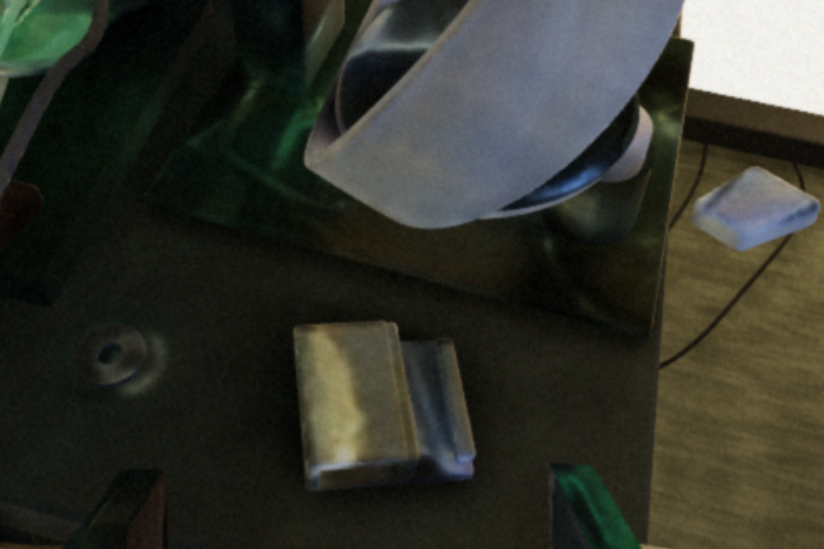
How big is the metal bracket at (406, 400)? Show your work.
True size ≈ 4.2 cm
Opposite edges: (299, 408), (464, 396)
Size in pixels = √((464 − 299)² + (408 − 396)²) = 165 px
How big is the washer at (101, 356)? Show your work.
True size ≈ 1.9 cm
Opposite edges: (73, 356), (146, 356)
Size in pixels = 146 − 73 = 73 px
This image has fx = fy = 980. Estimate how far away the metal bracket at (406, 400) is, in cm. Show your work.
Distance = focal length × true size / size in pixels = 980 × 4.2 / 165 = 24.9 cm
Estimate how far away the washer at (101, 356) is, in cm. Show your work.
Distance = focal length × true size / size in pixels = 980 × 1.9 / 73 = 25.5 cm
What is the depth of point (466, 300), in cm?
28.2
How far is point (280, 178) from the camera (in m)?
0.306
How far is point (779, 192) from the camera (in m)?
0.250
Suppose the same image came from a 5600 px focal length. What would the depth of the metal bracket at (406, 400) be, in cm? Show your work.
Distance = focal length × true size / size in pixels = 5600 × 4.2 / 165 = 142.5 cm
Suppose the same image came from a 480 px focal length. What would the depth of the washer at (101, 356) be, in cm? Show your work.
Distance = focal length × true size / size in pixels = 480 × 1.9 / 73 = 12.5 cm
